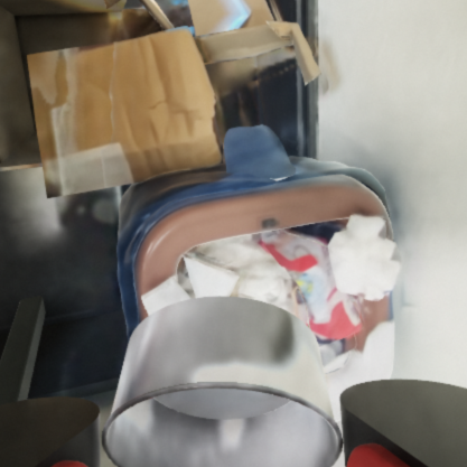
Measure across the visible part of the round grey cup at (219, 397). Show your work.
Real size: about 3.6 cm
Edges: (115, 397), (328, 397)
Size in the image = 328 - 115 = 213 px
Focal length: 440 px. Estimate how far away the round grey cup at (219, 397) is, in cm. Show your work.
Distance from the camera = focal length * real size / size in the image = 440 * 3.6 / 213 = 7.4 cm
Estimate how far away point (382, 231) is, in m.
0.366
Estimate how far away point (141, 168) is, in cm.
42.6
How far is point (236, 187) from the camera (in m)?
0.373
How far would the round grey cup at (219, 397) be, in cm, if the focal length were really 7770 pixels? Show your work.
Distance from the camera = focal length * real size / size in the image = 7770 * 3.6 / 213 = 131.3 cm
